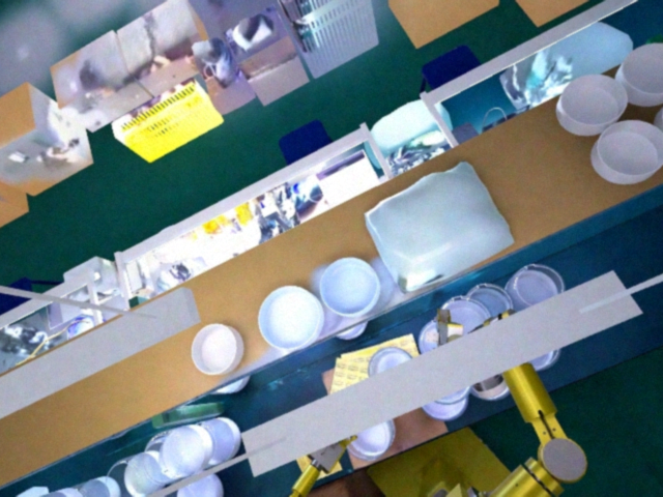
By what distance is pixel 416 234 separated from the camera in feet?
4.171

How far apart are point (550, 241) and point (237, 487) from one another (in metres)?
1.604

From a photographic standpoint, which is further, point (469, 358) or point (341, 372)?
point (341, 372)

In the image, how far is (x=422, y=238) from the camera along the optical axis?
1.266 meters

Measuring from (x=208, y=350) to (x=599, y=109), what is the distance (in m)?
1.474

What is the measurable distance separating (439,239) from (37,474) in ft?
6.992

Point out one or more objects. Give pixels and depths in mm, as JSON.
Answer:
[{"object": "clear white container", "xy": [178, 456], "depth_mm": 1613}, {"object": "white round container", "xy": [299, 321], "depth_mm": 1389}]

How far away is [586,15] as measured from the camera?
1490 mm

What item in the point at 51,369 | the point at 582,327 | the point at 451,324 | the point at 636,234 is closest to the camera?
the point at 582,327

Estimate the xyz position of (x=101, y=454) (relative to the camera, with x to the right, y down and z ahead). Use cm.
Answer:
(-105.1, 93.8, 190.7)

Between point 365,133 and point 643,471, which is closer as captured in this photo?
point 365,133

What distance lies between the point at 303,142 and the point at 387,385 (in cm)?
195.6

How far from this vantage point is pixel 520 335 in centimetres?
65.3

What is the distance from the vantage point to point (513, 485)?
105.9 cm

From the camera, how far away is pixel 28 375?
840 millimetres

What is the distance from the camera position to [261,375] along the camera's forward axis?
1.833m

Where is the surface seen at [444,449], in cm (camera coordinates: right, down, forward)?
(52.7, 93.7, 199.6)

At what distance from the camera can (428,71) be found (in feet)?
7.757
